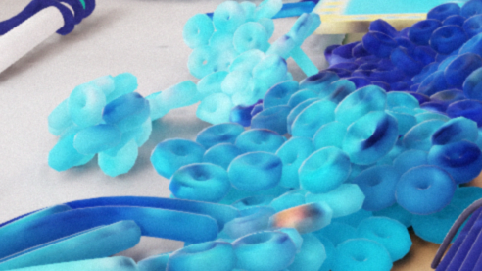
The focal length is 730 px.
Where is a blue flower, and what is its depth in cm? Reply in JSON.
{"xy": [354, 134], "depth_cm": 17.9}
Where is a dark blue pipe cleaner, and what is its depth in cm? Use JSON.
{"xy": [13, 22], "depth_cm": 35.7}
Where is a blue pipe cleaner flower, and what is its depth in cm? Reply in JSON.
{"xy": [234, 147], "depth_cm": 19.1}
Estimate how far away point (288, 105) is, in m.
0.219
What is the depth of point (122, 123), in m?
0.216
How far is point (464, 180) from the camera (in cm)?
18.0
